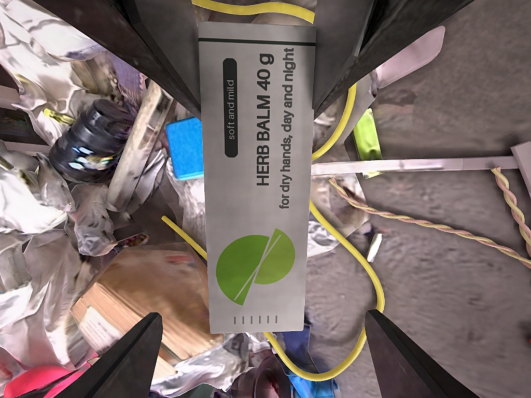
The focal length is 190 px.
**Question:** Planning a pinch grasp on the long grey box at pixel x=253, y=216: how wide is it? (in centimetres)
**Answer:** 4.5 centimetres

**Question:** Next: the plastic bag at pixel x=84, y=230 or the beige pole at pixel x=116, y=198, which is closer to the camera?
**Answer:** the plastic bag

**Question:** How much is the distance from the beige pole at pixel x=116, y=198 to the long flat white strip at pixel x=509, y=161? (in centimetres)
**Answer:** 46.7 centimetres

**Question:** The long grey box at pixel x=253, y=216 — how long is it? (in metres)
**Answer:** 0.133 metres

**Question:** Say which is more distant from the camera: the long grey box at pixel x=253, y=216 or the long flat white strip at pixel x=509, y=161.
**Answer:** the long flat white strip

